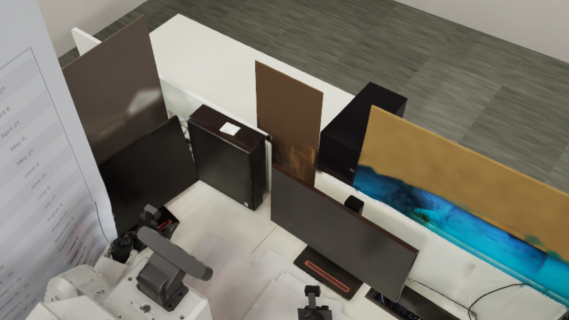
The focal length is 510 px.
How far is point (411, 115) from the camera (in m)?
3.21
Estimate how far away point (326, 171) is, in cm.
168.0
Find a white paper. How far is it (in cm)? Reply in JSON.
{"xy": [232, 280], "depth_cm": 175.7}
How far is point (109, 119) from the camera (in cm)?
186.2
